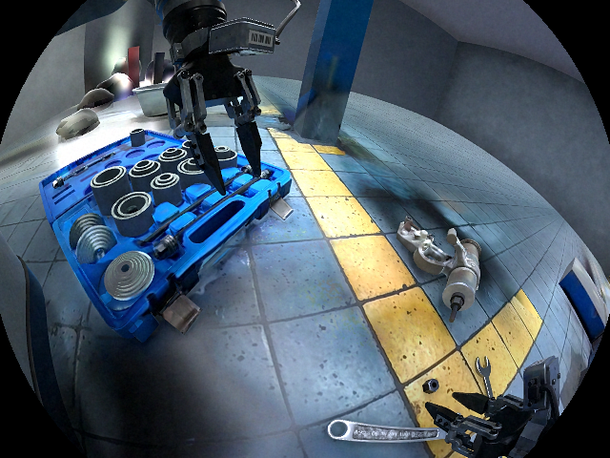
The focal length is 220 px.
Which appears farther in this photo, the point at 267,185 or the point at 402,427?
the point at 267,185

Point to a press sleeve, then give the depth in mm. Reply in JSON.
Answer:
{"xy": [103, 198], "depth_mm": 297}

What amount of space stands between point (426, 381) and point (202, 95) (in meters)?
0.45

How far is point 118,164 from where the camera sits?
1.576 feet

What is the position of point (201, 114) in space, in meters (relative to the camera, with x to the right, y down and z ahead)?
(-0.084, -0.093, 0.147)

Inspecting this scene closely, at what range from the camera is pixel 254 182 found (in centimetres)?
47.5

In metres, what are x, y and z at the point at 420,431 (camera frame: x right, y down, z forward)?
(0.156, 0.273, 0.172)

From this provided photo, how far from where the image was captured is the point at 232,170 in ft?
1.59

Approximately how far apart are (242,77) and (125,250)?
0.30m

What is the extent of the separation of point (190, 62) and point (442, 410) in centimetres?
42.4

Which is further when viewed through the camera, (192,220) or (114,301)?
(192,220)

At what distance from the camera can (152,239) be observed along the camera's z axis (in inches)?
12.02

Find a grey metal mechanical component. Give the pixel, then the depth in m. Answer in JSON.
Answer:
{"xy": [421, 244], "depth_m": 0.424}

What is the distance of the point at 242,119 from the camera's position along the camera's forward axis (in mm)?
202

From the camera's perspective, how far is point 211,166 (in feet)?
0.56

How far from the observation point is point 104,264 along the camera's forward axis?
23.0 centimetres

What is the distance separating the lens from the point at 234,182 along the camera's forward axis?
44.8 centimetres

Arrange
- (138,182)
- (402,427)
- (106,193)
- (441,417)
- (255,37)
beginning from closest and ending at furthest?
(255,37), (441,417), (402,427), (106,193), (138,182)

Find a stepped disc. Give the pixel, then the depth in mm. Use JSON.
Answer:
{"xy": [138, 268], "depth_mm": 236}

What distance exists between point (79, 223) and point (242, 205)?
0.31 meters
